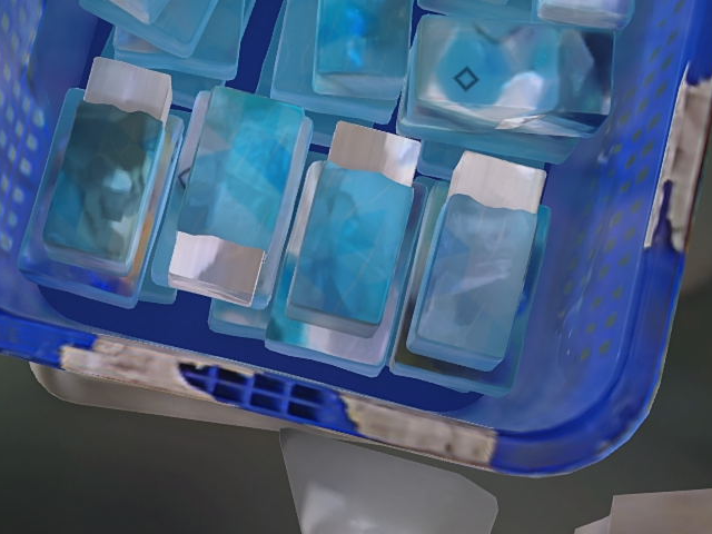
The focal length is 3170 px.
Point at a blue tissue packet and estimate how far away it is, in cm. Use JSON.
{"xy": [224, 179], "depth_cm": 221.1}
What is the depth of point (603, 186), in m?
2.24
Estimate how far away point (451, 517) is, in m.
2.66
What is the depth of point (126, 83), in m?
2.22
